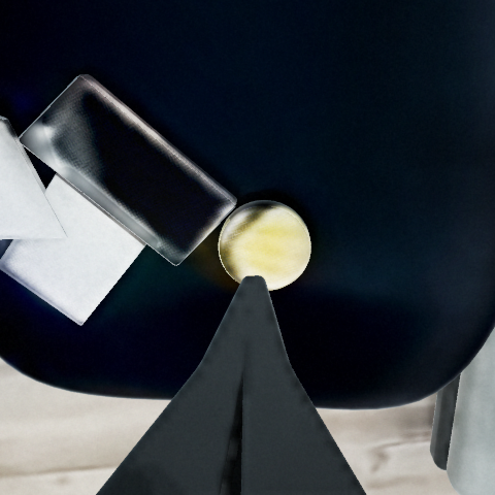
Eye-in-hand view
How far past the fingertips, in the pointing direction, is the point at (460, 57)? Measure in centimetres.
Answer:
29.9 cm
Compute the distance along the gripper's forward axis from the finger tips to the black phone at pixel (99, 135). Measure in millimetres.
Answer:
255 mm
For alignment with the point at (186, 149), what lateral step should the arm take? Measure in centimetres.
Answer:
7.3 cm to the left
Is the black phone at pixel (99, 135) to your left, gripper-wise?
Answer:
yes
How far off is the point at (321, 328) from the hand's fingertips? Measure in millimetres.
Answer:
358 mm
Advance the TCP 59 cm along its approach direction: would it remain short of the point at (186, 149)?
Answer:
no
